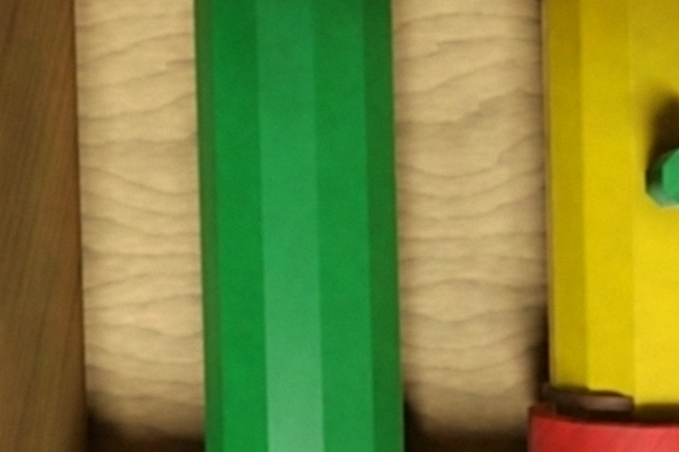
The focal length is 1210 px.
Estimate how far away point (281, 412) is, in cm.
24.2
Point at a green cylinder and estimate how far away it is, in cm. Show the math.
Position in the image: (278, 77)
Opposite edges: (200, 275), (399, 270)
Span in the image = √((399 - 200)² + (275 - 270)²) = 199 px
Real span ≈ 4.2 cm
Depth = focal length × real span / span in the image = 1210 × 4.2 / 199 = 25.5 cm
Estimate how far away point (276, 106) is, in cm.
24.1
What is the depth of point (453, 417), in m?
0.28
